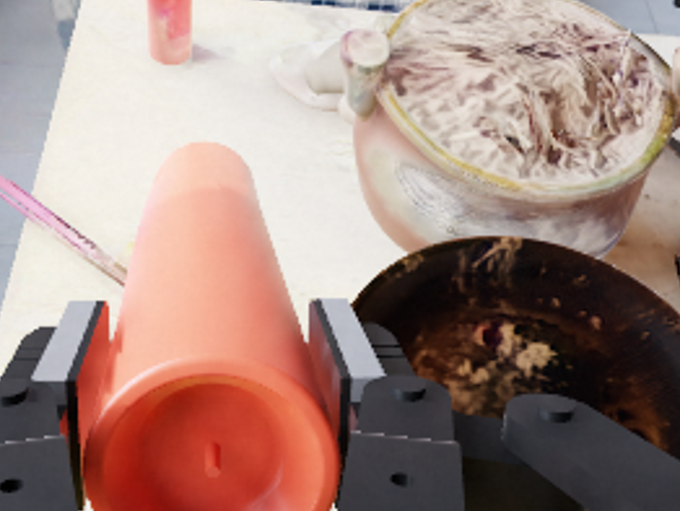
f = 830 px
Identify the one closer to the camera: the red candle at column 206, row 317 or point column 432, row 42. Answer: The red candle at column 206, row 317.
Identify the one closer to the camera: point column 525, row 271 or point column 585, row 35. Answer: Point column 525, row 271.
Identify the one closer to the camera: point column 382, row 1 or point column 660, row 374. Answer: Point column 660, row 374.
Identify the one closer to the camera: point column 234, row 444 or point column 359, row 71. Answer: Point column 234, row 444.
What distance is the incense burner at column 502, row 159 from the camera at? Answer: 462mm.
Distance, the incense burner at column 502, row 159 to the red candle at column 206, row 317? Answer: 355mm.
